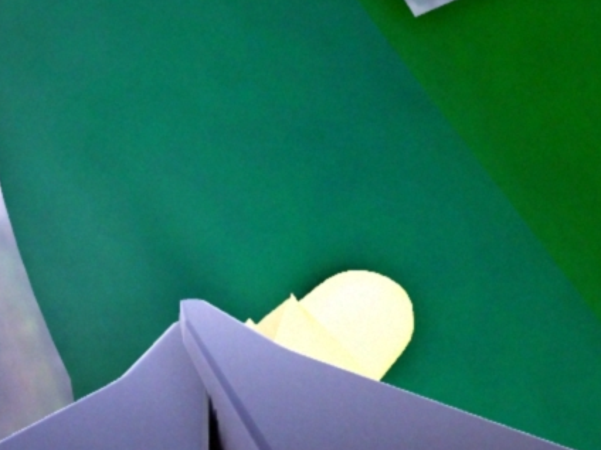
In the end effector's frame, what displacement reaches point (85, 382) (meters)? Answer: 0.021 m to the left / 0.074 m down / 0.109 m forward
